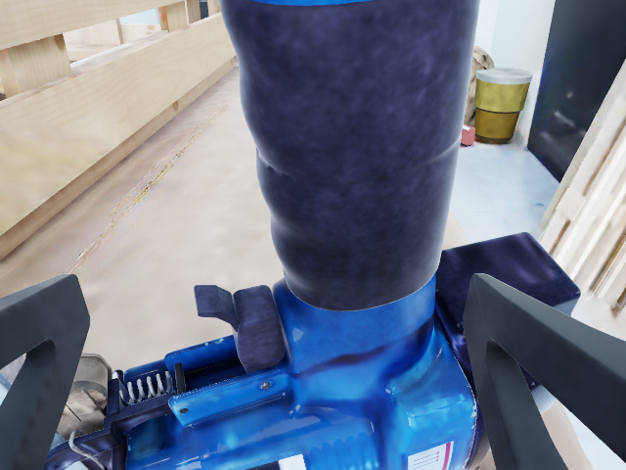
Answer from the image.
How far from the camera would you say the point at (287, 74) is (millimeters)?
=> 93 millimeters
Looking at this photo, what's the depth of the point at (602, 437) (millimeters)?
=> 61 millimeters
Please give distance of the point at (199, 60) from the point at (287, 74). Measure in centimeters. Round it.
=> 77 centimeters
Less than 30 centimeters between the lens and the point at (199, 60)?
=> nope
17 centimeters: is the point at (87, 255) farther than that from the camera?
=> yep
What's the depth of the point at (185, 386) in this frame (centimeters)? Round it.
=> 18 centimeters
